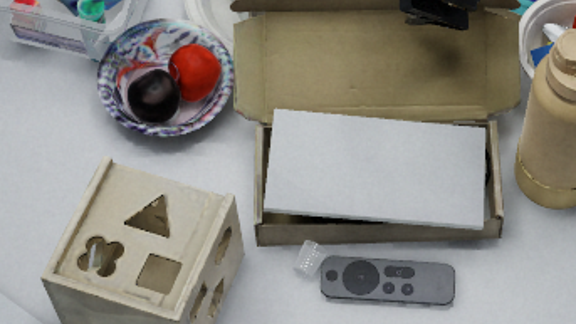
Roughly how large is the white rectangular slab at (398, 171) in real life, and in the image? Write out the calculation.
Actual size ≈ 23.0 cm
Edge pixels: (269, 160), (485, 179)
Size in the image = √((485 - 269)² + (179 - 160)²) = 217 px
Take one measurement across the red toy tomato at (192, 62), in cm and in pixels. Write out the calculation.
Actual size ≈ 6.1 cm
Edge pixels: (183, 45), (208, 94)
Size in the image = √((208 - 183)² + (94 - 45)²) = 55 px
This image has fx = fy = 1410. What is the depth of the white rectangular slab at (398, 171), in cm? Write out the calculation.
Depth = focal length · actual size / size in the image = 1410 · 23.0 / 217 = 149.4 cm
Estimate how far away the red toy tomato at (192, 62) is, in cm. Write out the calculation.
Depth = focal length · actual size / size in the image = 1410 · 6.1 / 55 = 156.4 cm
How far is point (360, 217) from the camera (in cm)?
146.8
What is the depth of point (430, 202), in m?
1.486
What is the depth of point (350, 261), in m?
1.496
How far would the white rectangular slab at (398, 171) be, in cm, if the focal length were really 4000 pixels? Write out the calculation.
Depth = focal length · actual size / size in the image = 4000 · 23.0 / 217 = 424.0 cm
